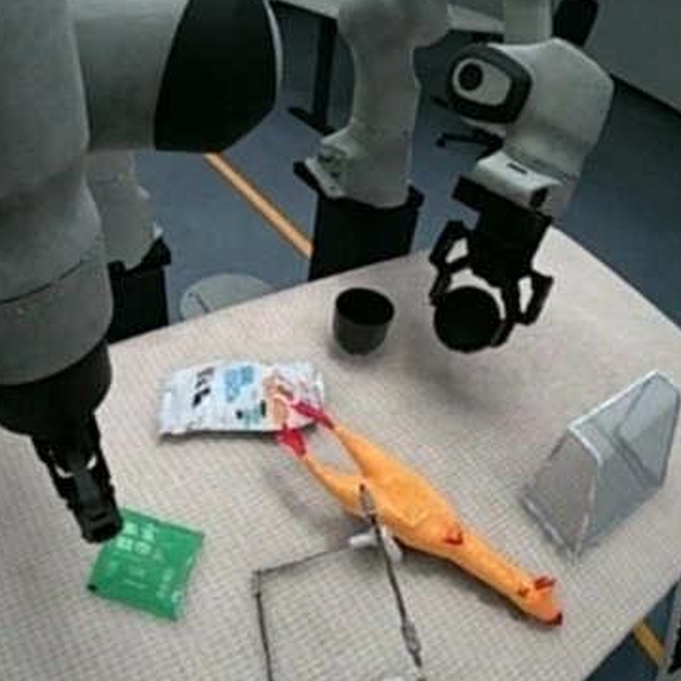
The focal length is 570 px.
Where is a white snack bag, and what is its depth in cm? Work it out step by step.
Position in the image: (257, 390)
Edge pixels: (161, 398), (322, 391)
Size in pixels = √((322 - 161)² + (398 - 391)²) = 161 px
Real size ≈ 18.3 cm
Distance = focal length · real size / size in pixels = 570 · 18.3 / 161 = 64.8 cm
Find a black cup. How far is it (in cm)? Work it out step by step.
Position in the image: (371, 320)
Edge pixels: (333, 311), (387, 331)
Size in pixels = √((387 - 333)² + (331 - 311)²) = 58 px
Real size ≈ 7.1 cm
Distance = focal length · real size / size in pixels = 570 · 7.1 / 58 = 69.8 cm
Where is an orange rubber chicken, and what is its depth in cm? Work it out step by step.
Position in the image: (417, 499)
Edge pixels: (406, 543), (438, 494)
Size in pixels = √((438 - 406)² + (543 - 494)²) = 59 px
Real size ≈ 5.5 cm
Distance = focal length · real size / size in pixels = 570 · 5.5 / 59 = 53.1 cm
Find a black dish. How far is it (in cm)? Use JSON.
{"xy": [457, 331], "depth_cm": 63.9}
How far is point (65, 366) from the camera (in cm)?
23.8
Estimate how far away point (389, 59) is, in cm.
75.0
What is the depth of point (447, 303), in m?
0.651
